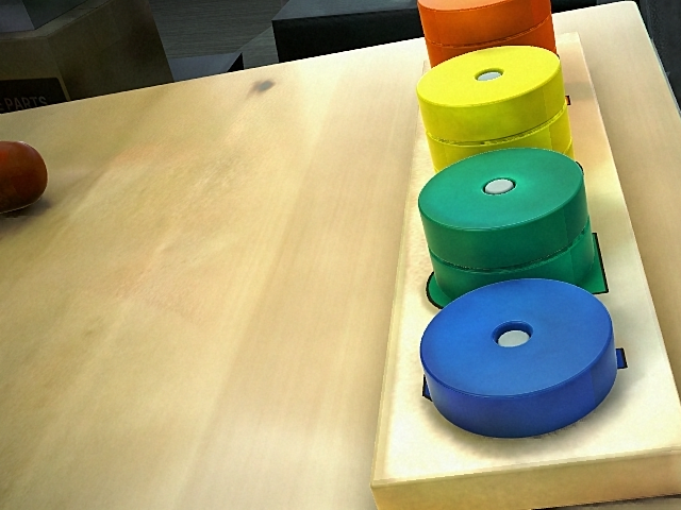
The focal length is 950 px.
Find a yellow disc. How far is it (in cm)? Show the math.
Position in the image: (443, 102)
Endpoints: (420, 108), (562, 80)
Size in pixels = √((562 - 420)² + (108 - 80)²) = 145 px
True size ≈ 3.6 cm
Distance = focal length × true size / size in pixels = 950 × 3.6 / 145 = 23.6 cm
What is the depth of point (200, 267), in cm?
27.8
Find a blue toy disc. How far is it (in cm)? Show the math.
Position in the image: (566, 375)
Endpoints: (426, 381), (613, 335)
Size in pixels = √((613 - 426)² + (381 - 335)²) = 193 px
True size ≈ 3.6 cm
Distance = focal length × true size / size in pixels = 950 × 3.6 / 193 = 17.7 cm
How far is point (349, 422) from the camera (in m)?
0.204
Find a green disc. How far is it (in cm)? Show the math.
Position in the image: (458, 213)
Endpoints: (422, 224), (585, 192)
Size in pixels = √((585 - 422)² + (224 - 192)²) = 166 px
True size ≈ 3.6 cm
Distance = focal length × true size / size in pixels = 950 × 3.6 / 166 = 20.6 cm
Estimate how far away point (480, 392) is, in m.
0.169
